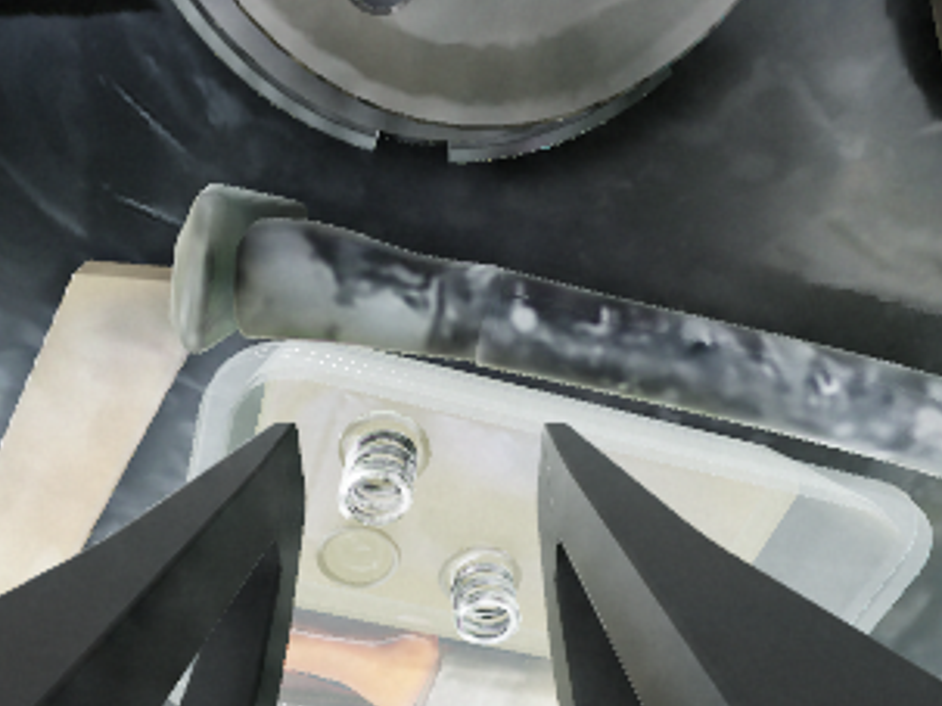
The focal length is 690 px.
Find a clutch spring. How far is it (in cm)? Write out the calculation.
Pixel: (408, 471)
Opposite edges: (371, 524), (385, 429)
Apparent span = √((385 - 371)² + (524 - 429)²) = 96 px
Real span ≈ 2.5 cm
Distance from the camera = focal length · real span / apparent span = 690 · 2.5 / 96 = 18.0 cm
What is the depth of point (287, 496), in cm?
8.1
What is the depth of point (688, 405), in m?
0.14
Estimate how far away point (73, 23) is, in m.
0.14
